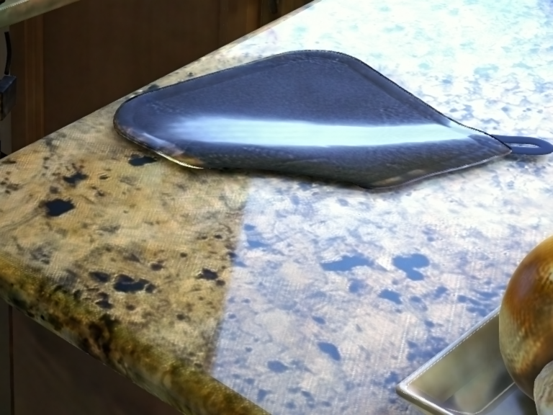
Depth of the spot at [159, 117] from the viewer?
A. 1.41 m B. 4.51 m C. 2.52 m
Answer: A
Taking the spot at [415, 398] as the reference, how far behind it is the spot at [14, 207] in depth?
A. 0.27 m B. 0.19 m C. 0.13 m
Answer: B
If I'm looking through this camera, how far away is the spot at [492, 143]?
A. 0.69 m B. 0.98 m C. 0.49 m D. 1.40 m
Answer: D
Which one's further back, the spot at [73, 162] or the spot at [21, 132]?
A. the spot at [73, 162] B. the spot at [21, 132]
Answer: B
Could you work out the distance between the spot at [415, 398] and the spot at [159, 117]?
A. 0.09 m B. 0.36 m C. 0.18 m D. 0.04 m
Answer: B
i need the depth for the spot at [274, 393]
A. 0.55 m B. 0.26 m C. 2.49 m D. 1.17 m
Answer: D
